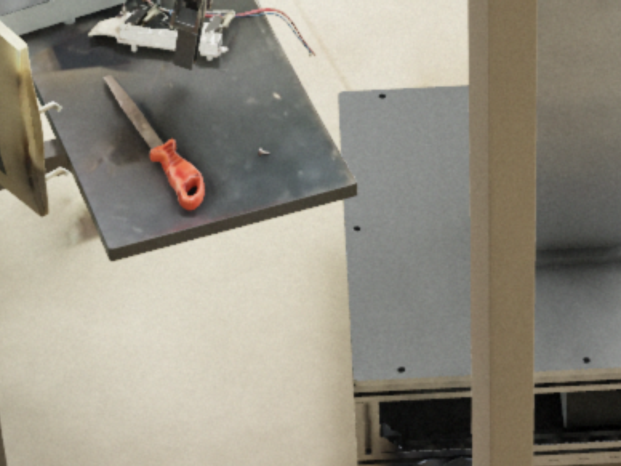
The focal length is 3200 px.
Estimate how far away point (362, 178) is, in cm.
423.6
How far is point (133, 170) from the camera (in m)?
3.543
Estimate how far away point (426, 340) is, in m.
4.017
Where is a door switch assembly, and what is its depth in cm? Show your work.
Location: (127, 26)
Edge pixels: (132, 50), (134, 9)
Size in pixels = √((134 − 132)² + (50 − 9)²) = 41 px
Real size ≈ 4.9 cm
Depth = focal length × real size ÷ size in pixels = 3200 × 4.9 ÷ 41 = 382.4 cm
